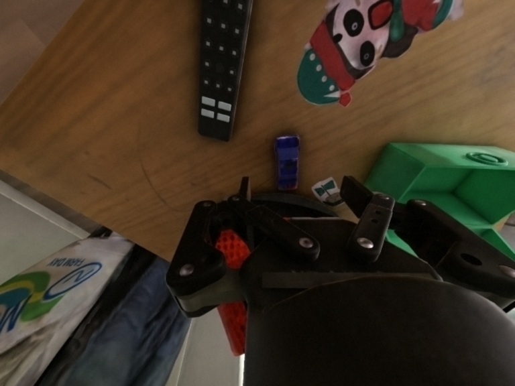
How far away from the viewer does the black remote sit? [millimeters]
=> roughly 142 mm
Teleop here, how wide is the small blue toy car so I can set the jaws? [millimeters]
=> roughly 24 mm
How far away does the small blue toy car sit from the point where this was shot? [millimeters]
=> roughly 174 mm
